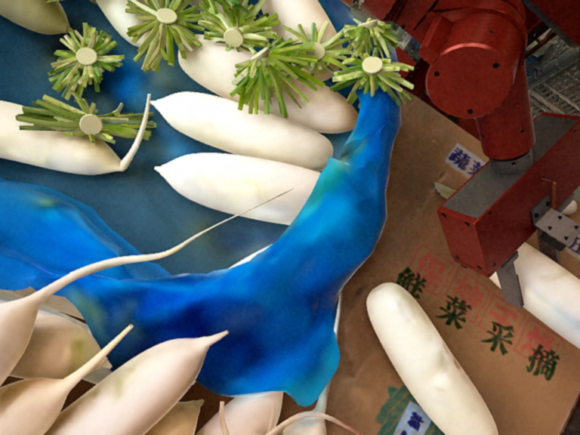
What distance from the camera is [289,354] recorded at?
0.460m

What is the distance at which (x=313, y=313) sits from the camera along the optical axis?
45.2cm

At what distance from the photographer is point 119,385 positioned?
0.347m

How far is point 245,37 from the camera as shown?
473 millimetres

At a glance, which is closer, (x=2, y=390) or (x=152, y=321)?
(x=2, y=390)

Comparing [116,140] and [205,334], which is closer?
[205,334]

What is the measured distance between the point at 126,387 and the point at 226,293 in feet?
0.363

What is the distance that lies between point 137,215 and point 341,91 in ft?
0.979

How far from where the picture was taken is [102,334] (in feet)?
1.275

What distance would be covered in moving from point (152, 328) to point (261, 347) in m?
0.120

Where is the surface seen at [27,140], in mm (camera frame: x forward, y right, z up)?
(441, -275, 81)

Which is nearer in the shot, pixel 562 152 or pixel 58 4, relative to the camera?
pixel 562 152

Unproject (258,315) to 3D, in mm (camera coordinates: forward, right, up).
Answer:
(411, -31, -96)

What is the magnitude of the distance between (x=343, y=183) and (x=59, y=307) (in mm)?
312

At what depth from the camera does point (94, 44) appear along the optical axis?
49.5 cm

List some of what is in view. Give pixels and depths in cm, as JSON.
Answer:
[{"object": "cut radish", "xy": [85, 63], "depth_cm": 48.2}, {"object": "white radish", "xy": [445, 399], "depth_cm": 44.9}]

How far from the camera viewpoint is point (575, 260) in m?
0.558

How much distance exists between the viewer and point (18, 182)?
0.481 meters
